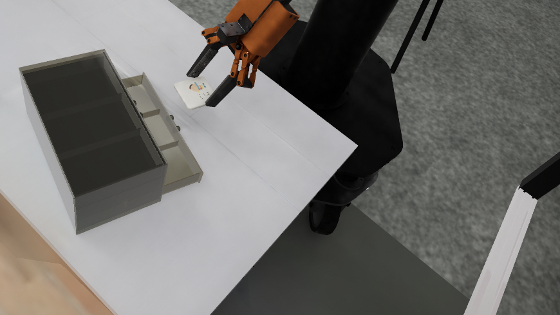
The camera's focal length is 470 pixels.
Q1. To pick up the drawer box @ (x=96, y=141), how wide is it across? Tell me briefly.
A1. Roughly 20.8cm.

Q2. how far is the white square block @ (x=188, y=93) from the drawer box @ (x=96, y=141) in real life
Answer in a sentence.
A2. I get 17.9cm.

